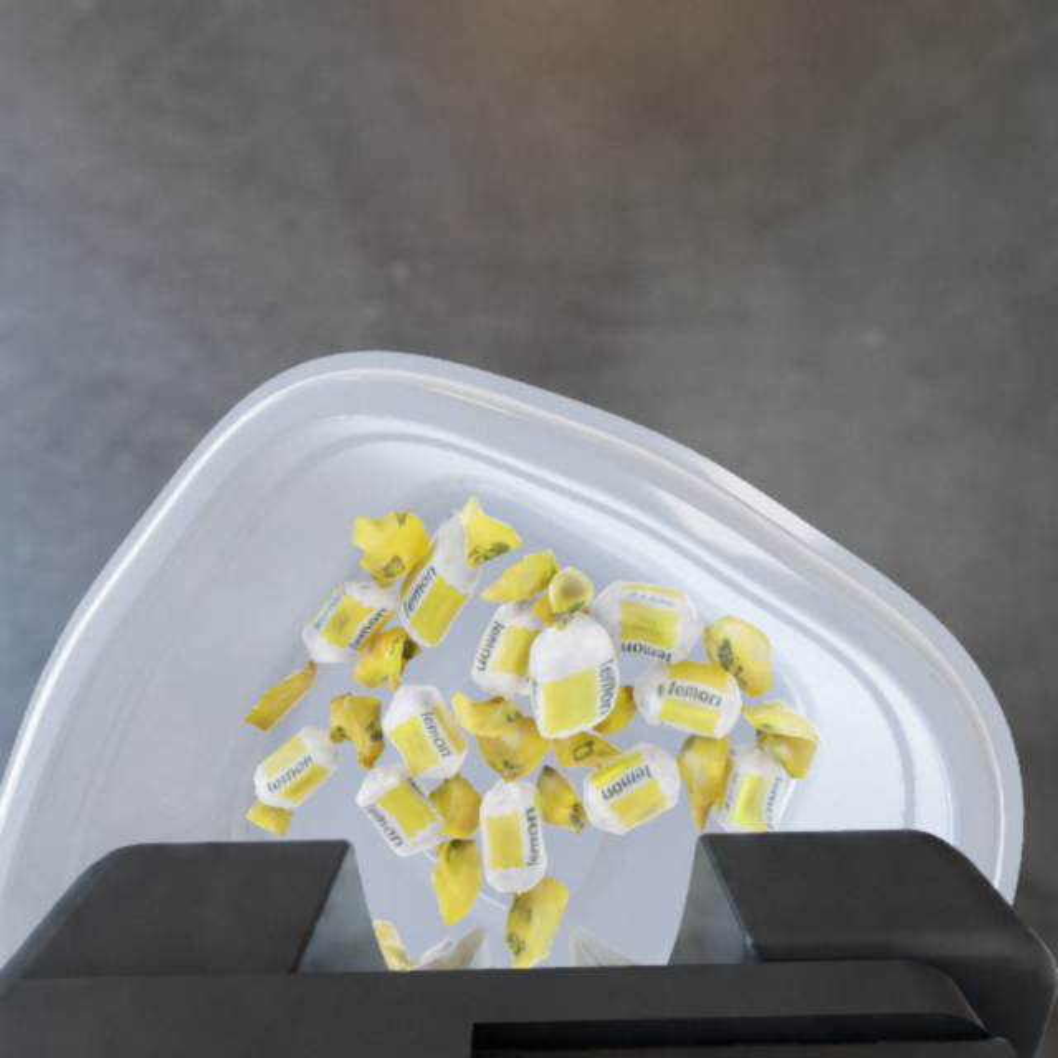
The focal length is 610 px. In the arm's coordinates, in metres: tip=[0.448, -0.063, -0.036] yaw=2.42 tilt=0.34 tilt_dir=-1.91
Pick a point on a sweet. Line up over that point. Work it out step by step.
Sweet: pixel (538, 911)
Where the gripper would land: (536, 903)
Offset right in the picture ≈ 0.001 m
Offset up in the picture ≈ -0.002 m
Picture right, in the arm's axes = (cos(yaw), sin(yaw)) = (cos(2.42), sin(2.42)) = (-0.751, 0.661)
Picture up, in the arm's axes = (-sin(yaw), cos(yaw)) = (-0.661, -0.751)
Move = offset right × picture right + offset up × picture up = 0.001 × (-0.751, 0.661) + (-0.002) × (-0.661, -0.751) = (0.001, 0.002) m
Goal = tip + move = (0.448, -0.063) + (0.001, 0.002) = (0.449, -0.061) m
Length of the move = √(0.001² + 0.002²) = 0.002 m
Lined up before moving (within 0.02 m)? 0.002 < 0.02, so yes
